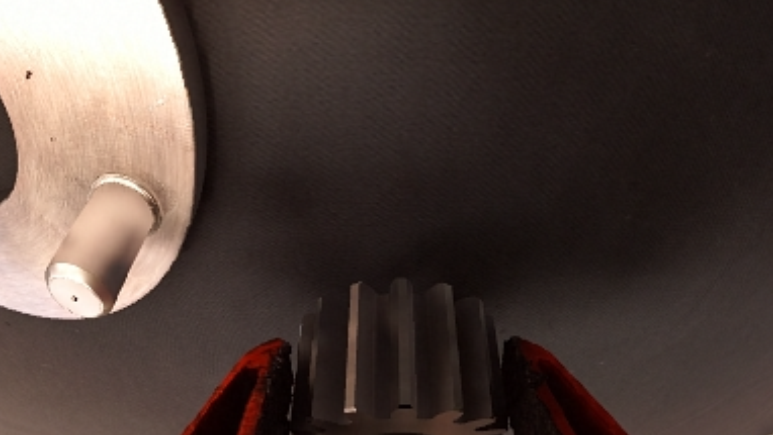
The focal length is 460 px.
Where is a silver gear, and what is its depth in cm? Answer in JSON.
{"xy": [389, 369], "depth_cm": 7.7}
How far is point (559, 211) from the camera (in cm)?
10.0
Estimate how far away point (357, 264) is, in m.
0.111
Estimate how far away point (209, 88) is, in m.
0.080
